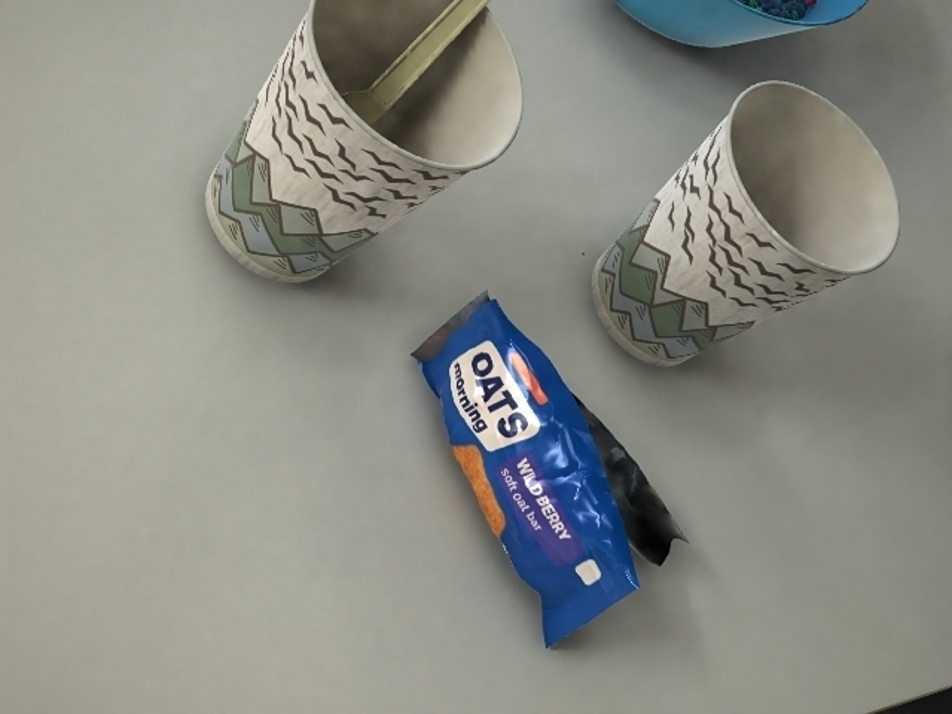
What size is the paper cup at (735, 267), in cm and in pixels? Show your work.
Real size ≈ 13.2 cm
Edges: (652, 364), (857, 126)
Size in the image = √((857 − 652)² + (364 − 126)²) = 314 px
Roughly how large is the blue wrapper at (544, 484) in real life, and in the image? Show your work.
Real size ≈ 12.8 cm
Edges: (441, 326), (620, 599)
Size in the image = √((620 − 441)² + (599 − 326)²) = 326 px
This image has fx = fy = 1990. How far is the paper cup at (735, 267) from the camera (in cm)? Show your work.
Distance from the camera = focal length × real size ÷ size in the image = 1990 × 13.2 ÷ 314 = 83.7 cm
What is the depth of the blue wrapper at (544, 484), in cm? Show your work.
Distance from the camera = focal length × real size ÷ size in the image = 1990 × 12.8 ÷ 326 = 78.1 cm
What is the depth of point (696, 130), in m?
0.944
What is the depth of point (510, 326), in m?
0.765
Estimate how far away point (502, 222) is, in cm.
85.0
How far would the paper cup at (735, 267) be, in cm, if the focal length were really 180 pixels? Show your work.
Distance from the camera = focal length × real size ÷ size in the image = 180 × 13.2 ÷ 314 = 7.6 cm
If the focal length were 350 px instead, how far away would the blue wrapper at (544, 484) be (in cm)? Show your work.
Distance from the camera = focal length × real size ÷ size in the image = 350 × 12.8 ÷ 326 = 13.7 cm
